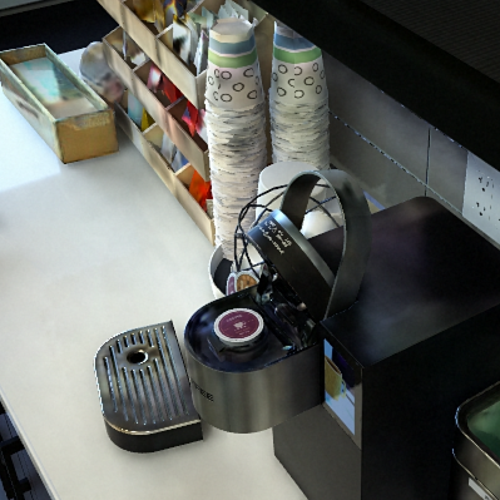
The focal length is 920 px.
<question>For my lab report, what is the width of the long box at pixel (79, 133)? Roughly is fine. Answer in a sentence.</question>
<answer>Side to side, the width of the long box at pixel (79, 133) is about 14cm.</answer>
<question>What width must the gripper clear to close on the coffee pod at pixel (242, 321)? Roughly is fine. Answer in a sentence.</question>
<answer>The true width of the coffee pod at pixel (242, 321) is 5cm.</answer>
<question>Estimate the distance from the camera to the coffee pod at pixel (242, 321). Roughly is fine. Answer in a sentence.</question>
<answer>The coffee pod at pixel (242, 321) sits 95cm from the camera.</answer>
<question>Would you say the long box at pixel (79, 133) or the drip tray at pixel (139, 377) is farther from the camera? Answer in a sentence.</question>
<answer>Between the long box at pixel (79, 133) and the drip tray at pixel (139, 377), the object deeper in the scene is the long box.</answer>
